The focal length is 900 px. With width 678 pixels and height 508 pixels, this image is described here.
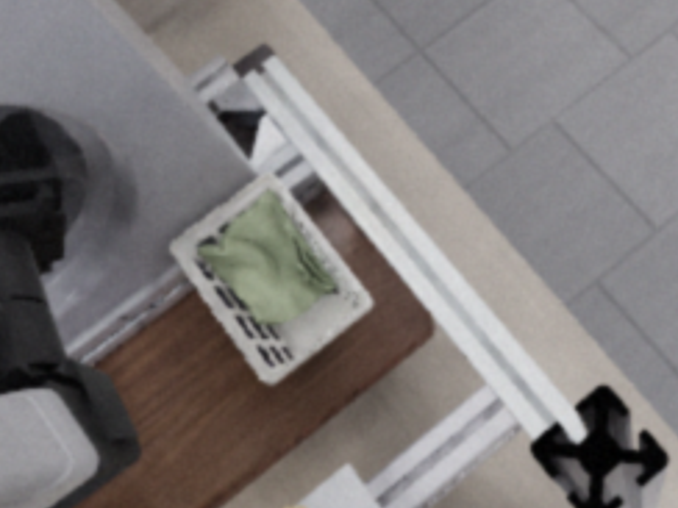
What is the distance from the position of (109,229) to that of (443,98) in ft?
3.73

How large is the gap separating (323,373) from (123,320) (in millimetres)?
172

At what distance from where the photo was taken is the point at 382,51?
1.86m

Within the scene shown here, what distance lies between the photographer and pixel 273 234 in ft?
2.55

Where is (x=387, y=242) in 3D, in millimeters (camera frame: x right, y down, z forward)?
(42, -9, 752)

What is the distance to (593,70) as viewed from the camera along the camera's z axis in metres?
1.71

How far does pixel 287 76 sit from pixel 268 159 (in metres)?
0.08

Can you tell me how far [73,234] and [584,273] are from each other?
40.99 inches

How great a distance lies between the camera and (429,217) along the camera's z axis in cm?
92.8

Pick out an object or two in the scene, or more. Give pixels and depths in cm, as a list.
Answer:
- green cloth [265, 248]: 78.7 cm
- white basket [309, 334]: 77.7 cm

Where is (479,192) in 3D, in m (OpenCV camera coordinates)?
(0.264, -0.115, 1.695)

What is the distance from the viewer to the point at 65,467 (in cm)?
50.3

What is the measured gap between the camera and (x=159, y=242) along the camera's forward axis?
0.77 metres

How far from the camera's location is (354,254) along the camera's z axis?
2.618 feet

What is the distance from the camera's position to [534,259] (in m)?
1.62
